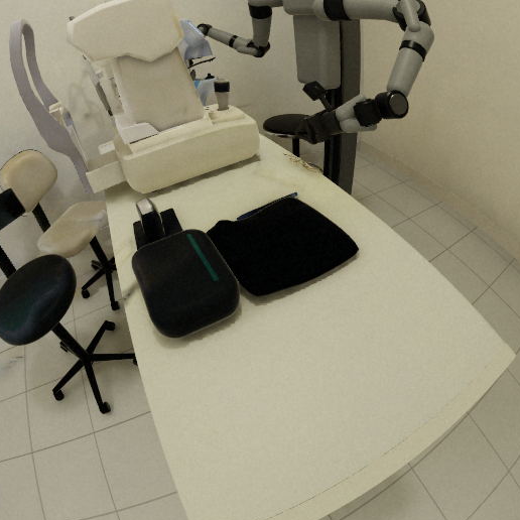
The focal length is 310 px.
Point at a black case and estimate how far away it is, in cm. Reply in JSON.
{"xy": [184, 260], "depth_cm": 44.9}
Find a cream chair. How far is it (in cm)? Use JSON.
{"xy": [81, 232], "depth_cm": 135.1}
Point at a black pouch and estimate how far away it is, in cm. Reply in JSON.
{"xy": [288, 244], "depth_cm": 48.1}
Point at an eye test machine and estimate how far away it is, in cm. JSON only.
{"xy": [160, 100], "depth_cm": 58.3}
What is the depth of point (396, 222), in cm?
171.0
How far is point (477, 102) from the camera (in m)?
1.177
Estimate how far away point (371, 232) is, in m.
0.514
